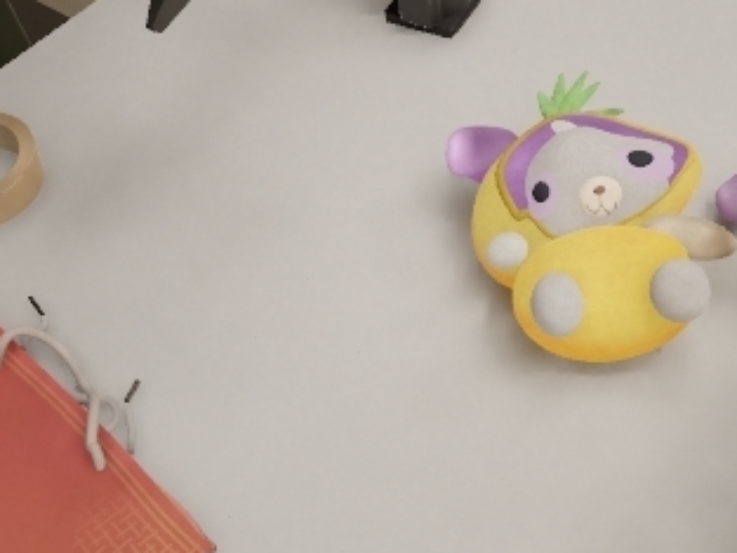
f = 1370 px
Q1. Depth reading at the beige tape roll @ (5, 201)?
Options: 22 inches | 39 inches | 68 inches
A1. 39 inches

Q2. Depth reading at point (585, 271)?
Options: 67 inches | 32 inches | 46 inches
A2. 32 inches

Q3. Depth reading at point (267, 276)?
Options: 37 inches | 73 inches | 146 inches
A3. 37 inches

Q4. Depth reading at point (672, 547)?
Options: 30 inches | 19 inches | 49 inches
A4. 30 inches

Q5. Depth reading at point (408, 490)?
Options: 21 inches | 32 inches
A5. 32 inches

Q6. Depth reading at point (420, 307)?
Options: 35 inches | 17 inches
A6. 35 inches

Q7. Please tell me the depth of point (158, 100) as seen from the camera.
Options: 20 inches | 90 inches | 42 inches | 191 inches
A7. 42 inches

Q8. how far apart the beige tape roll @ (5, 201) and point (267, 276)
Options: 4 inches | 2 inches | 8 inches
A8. 8 inches

